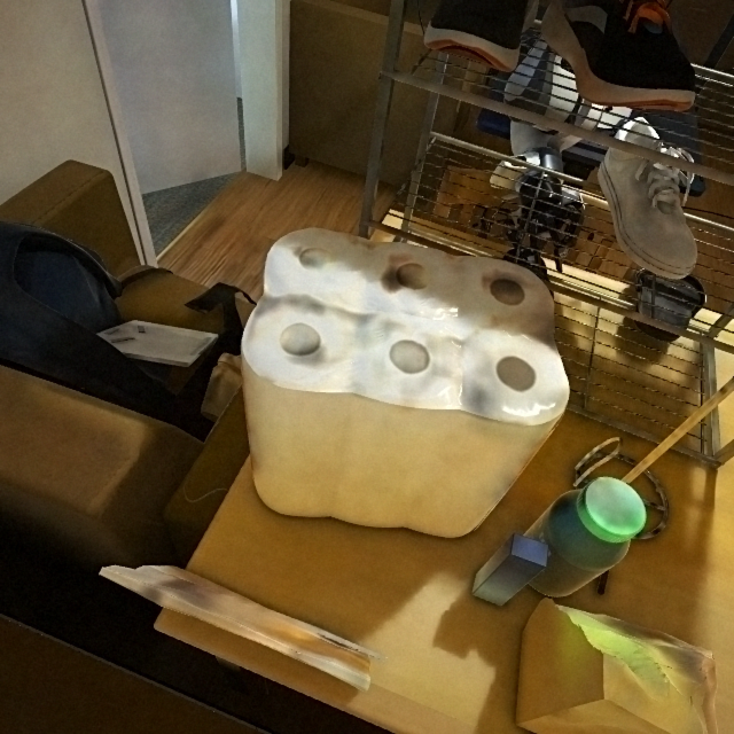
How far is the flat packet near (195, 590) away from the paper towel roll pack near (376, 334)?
30.6 cm
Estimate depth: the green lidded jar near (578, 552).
56.3 cm
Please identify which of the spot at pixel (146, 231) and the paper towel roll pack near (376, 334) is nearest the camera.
the paper towel roll pack near (376, 334)
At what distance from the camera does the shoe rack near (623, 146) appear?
55.0 cm
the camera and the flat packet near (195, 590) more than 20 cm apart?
yes
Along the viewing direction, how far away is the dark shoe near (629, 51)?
54.0 cm
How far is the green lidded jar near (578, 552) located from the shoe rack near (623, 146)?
42.5 cm
